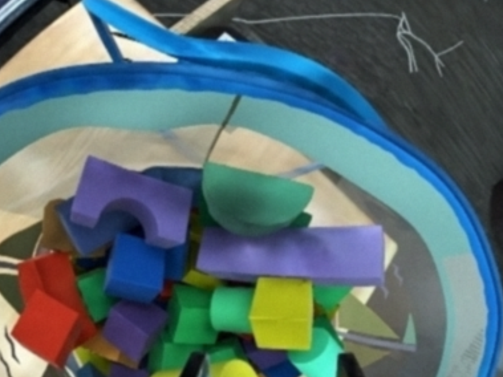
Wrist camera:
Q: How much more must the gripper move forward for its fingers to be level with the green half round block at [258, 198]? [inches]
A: 2.9 inches along the approach axis.
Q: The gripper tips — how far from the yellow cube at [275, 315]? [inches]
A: 2.0 inches, roughly.
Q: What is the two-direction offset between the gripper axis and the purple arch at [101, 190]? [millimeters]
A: The in-plane displacement from the gripper axis to the purple arch at [101, 190] amounts to 102 millimeters to the left and 78 millimeters up.
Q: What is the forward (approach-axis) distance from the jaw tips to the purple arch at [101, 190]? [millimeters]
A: 41 millimeters along the approach axis.
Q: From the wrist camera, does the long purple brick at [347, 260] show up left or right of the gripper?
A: Right, that's it.
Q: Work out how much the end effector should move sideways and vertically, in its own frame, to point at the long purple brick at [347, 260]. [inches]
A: Go 1.8 inches to the right and 1.4 inches up.
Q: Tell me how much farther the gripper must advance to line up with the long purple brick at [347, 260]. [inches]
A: Still 2.5 inches.
